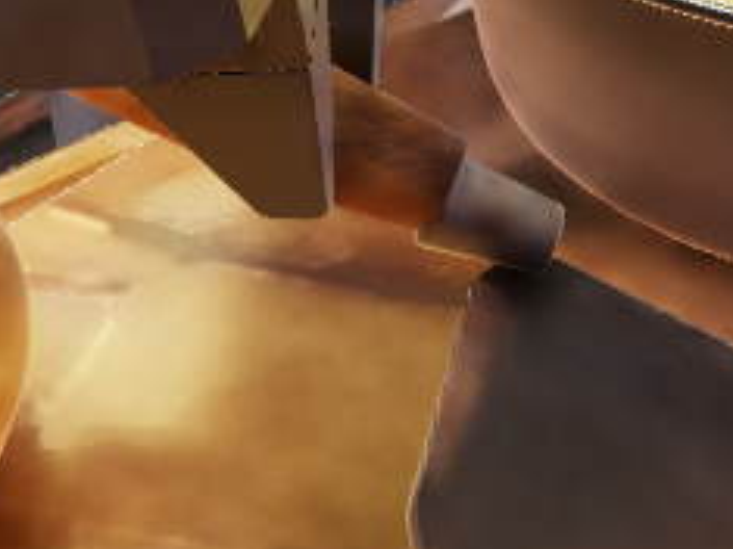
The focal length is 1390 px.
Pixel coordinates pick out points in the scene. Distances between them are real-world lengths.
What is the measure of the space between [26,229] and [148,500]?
0.087 meters

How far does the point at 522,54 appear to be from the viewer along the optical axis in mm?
322

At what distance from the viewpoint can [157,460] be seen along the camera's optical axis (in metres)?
0.266

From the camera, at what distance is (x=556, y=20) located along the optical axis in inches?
11.52

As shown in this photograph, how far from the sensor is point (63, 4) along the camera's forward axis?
0.097 meters

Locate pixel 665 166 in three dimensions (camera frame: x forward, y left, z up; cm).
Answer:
(31.1, -6.3, 2.3)

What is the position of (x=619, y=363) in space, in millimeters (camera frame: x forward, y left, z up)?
(210, -36, -13)

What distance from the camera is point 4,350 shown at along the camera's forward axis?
22.0cm

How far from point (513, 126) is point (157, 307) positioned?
124mm

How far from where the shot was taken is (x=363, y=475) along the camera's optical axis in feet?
0.862

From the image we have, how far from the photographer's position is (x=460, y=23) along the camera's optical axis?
0.413 meters

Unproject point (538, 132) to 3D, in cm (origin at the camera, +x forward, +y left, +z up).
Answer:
(34.5, -4.1, 3.4)

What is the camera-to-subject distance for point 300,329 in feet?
0.957

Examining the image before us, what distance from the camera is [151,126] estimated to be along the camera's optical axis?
0.208m

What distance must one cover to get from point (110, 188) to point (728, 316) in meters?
0.143

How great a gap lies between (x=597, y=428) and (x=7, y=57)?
118 millimetres
